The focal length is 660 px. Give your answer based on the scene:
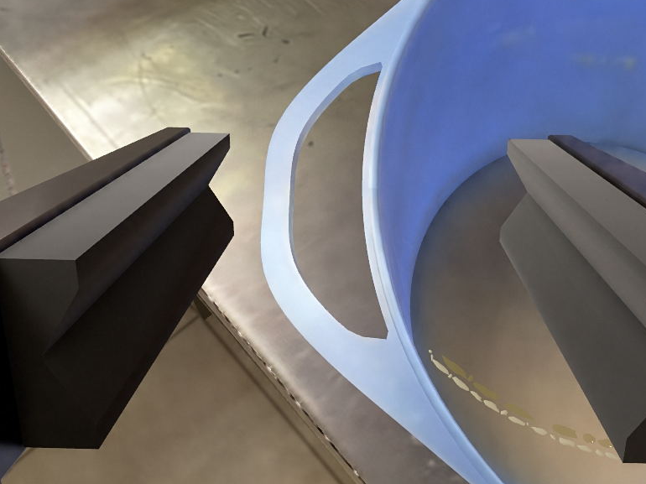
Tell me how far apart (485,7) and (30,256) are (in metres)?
0.28

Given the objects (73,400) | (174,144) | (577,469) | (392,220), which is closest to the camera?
(73,400)

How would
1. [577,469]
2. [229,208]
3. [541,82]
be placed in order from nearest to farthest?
1. [577,469]
2. [541,82]
3. [229,208]

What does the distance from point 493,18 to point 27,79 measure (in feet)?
1.03

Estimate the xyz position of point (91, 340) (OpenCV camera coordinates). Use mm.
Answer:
(-25, 10, 73)

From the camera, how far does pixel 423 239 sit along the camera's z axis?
39.0 cm

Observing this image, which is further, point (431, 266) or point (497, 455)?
point (431, 266)

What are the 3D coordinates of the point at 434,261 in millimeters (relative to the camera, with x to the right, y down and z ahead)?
(65, 11, 385)

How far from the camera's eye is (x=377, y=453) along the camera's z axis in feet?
1.19

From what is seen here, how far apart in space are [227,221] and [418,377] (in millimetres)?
98

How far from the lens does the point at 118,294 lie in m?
0.08

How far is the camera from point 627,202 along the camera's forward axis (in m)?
0.08

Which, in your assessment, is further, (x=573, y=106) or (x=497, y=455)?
(x=573, y=106)

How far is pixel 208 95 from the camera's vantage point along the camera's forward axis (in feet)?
1.48

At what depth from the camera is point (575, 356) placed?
7.9cm

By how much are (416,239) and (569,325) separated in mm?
289

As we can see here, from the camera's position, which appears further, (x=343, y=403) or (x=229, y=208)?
(x=229, y=208)

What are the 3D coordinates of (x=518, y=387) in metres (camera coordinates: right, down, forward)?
(0.107, 0.079, 0.358)

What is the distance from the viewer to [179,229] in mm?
106

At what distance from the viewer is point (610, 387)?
69 millimetres

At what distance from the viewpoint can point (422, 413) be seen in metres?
0.20

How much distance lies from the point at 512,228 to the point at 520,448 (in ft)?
0.85

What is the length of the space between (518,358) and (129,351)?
319mm
